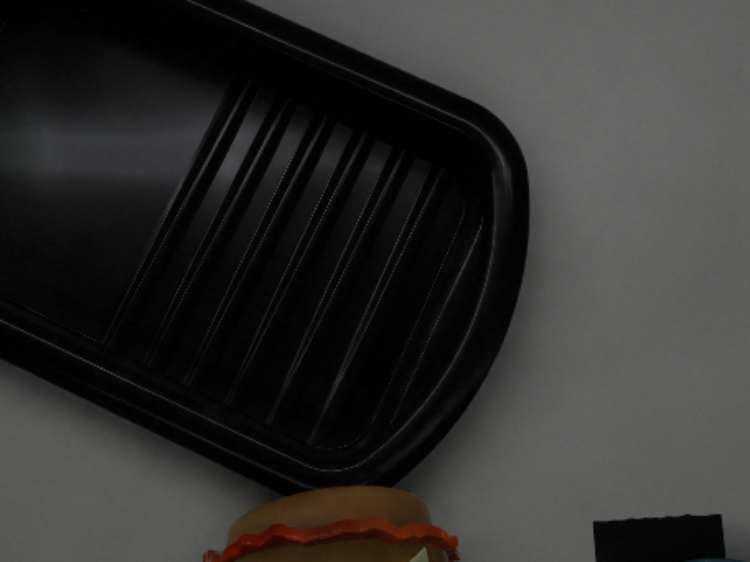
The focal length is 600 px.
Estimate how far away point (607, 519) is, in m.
0.224
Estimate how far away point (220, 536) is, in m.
0.224
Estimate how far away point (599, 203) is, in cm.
23.9
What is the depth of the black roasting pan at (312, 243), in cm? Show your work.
True span ≈ 15.1 cm
Edge pixels: (76, 395), (263, 8)
Apparent span = sqrt((263 - 76)^2 + (395 - 8)^2) = 430 px
Depth = focal length * true span / apparent span = 600 * 15.1 / 430 = 21.1 cm
